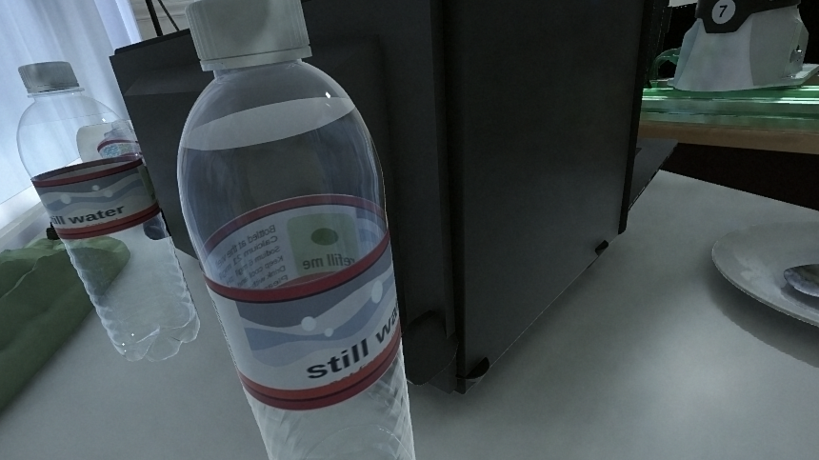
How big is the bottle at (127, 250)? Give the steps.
Actual size ≈ 17.4 cm
Edges: (47, 89), (178, 351)
Size in pixels = √((178 - 47)² + (351 - 89)²) = 293 px
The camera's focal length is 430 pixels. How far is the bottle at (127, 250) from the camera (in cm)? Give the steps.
Depth = focal length × actual size / size in pixels = 430 × 17.4 / 293 = 25.5 cm
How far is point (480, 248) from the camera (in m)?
0.190
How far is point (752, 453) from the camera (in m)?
0.191
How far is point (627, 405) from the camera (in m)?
0.222
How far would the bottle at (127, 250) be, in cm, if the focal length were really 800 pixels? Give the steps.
Depth = focal length × actual size / size in pixels = 800 × 17.4 / 293 = 47.5 cm
